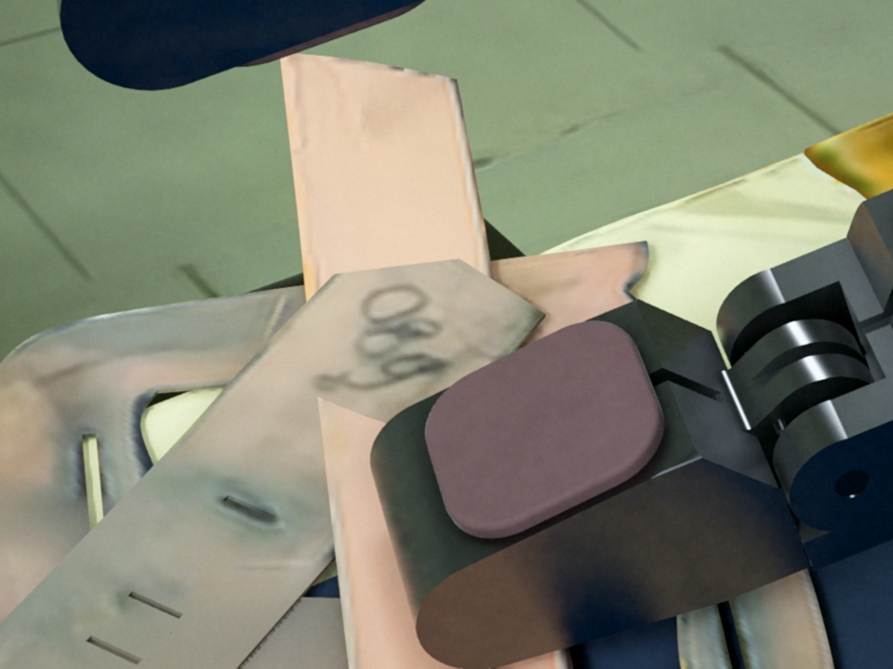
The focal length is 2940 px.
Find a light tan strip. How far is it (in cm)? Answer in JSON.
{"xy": [352, 183], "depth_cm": 48.2}
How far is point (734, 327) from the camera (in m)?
0.41
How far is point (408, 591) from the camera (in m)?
0.39
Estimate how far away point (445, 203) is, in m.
0.48
